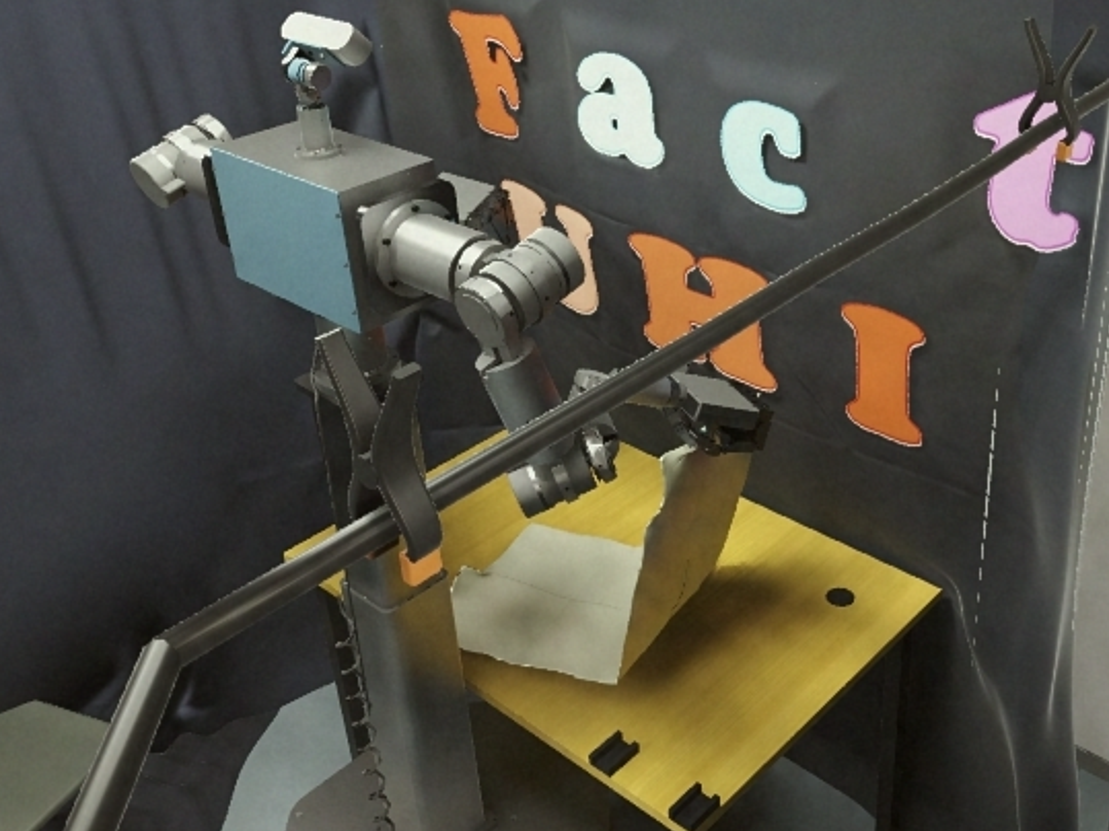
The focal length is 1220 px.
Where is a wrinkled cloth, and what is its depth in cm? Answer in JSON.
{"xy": [593, 636], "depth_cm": 238.6}
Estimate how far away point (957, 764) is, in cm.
265.8
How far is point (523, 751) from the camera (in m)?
2.61
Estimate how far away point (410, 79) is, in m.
2.82
